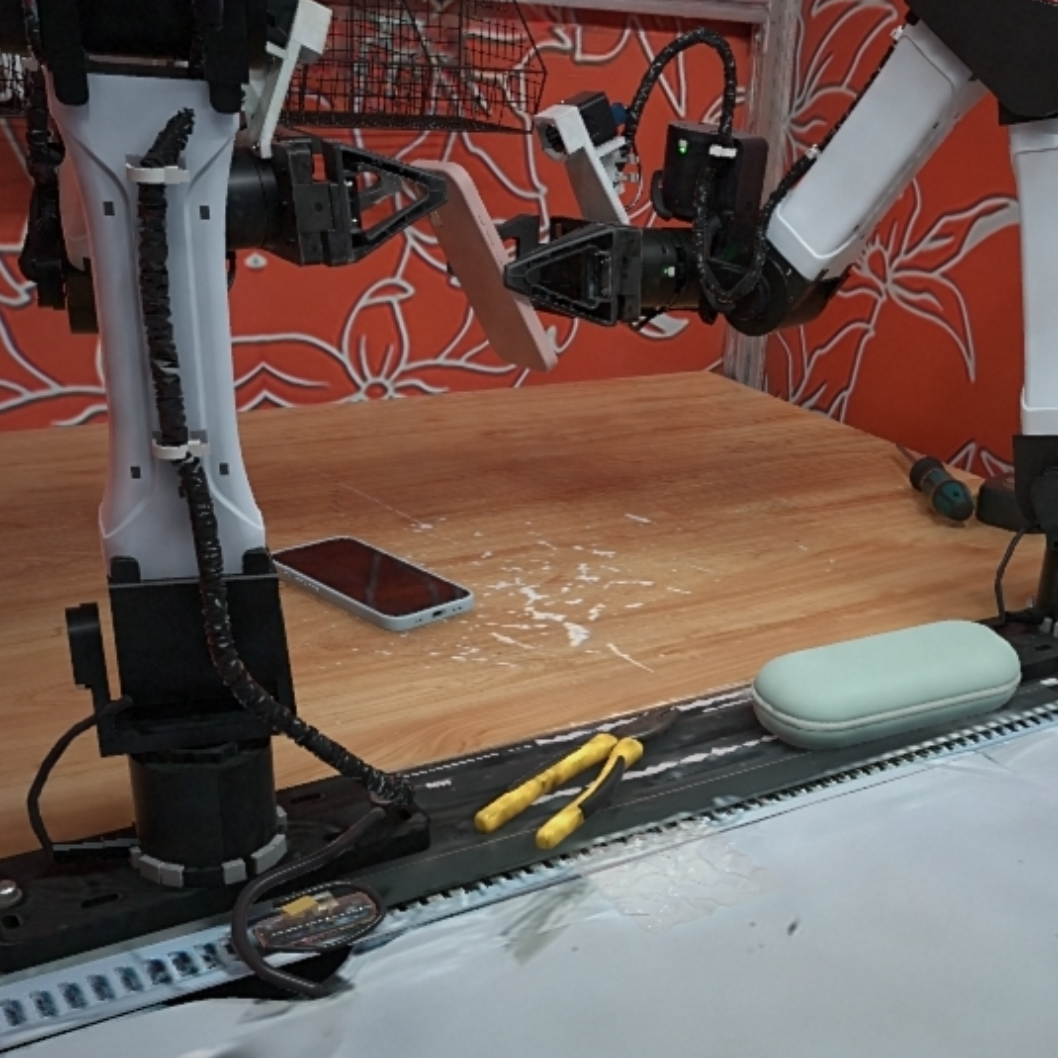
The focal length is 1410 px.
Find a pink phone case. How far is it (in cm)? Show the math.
Location: (475, 236)
Endpoints: (429, 160), (533, 369)
Span in the image = √((533 - 429)² + (369 - 160)²) = 233 px
True span ≈ 15.2 cm
Depth = focal length · true span / span in the image = 1410 · 15.2 / 233 = 92.0 cm
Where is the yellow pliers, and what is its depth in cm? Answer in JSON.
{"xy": [635, 732], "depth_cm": 80.8}
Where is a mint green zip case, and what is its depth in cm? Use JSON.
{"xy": [952, 673], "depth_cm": 85.1}
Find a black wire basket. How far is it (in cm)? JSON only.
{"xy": [384, 123], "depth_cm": 124.1}
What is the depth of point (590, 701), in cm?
86.0
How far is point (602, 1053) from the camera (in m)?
0.575
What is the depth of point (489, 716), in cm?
83.0
